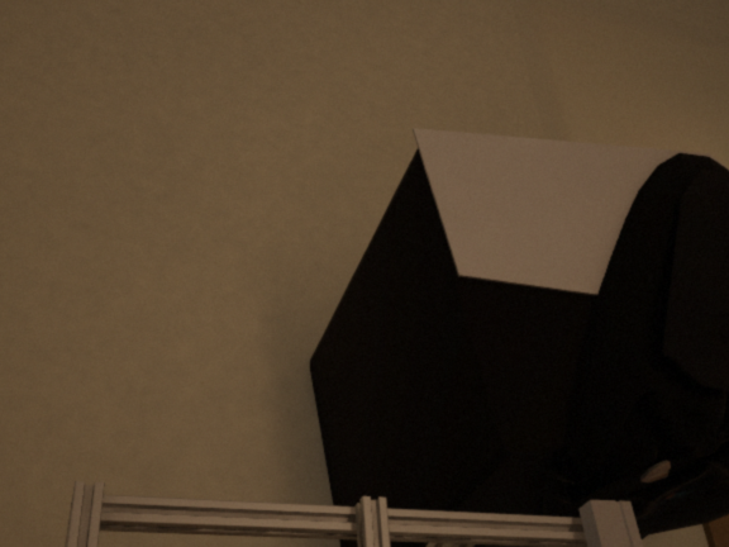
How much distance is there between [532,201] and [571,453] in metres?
0.324

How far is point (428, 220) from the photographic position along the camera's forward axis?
3.295ft

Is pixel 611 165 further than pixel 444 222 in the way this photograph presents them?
Yes

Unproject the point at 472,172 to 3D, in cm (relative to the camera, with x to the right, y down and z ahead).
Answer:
(12.6, -11.7, 104.1)

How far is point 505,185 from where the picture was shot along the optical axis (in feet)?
3.432

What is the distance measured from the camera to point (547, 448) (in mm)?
847

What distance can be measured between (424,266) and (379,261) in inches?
5.51

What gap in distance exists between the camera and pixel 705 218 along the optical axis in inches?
41.93

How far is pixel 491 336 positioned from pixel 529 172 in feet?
0.842

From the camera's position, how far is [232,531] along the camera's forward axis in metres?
0.682

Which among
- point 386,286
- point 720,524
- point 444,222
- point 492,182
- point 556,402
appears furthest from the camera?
point 720,524

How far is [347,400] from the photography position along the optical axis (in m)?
1.236

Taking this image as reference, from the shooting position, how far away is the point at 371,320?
1.160 metres

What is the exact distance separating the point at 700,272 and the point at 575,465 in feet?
0.957

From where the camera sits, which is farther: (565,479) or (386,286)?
(386,286)

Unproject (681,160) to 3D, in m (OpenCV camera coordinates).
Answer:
(0.419, -0.150, 1.171)

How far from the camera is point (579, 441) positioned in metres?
0.845
